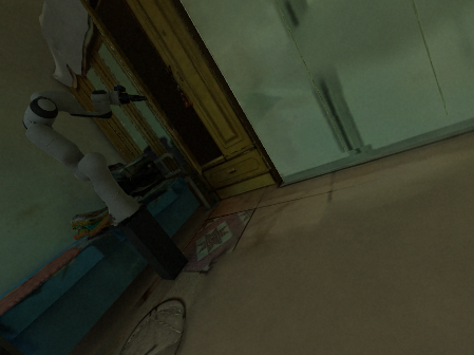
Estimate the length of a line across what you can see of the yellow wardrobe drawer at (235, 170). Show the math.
Real size: about 22.5 cm
Opposite edges: (229, 155), (240, 179)
Size in the image = sqrt((240 - 229)^2 + (179 - 155)^2) = 26 px
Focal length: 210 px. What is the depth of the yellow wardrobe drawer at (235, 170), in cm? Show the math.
Depth = focal length * real size / size in the image = 210 * 22.5 / 26 = 181.7 cm
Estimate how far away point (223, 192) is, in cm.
187.2
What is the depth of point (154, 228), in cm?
119.8
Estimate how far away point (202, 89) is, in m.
1.432
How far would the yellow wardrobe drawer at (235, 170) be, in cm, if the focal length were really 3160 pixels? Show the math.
Depth = focal length * real size / size in the image = 3160 * 22.5 / 26 = 2734.6 cm
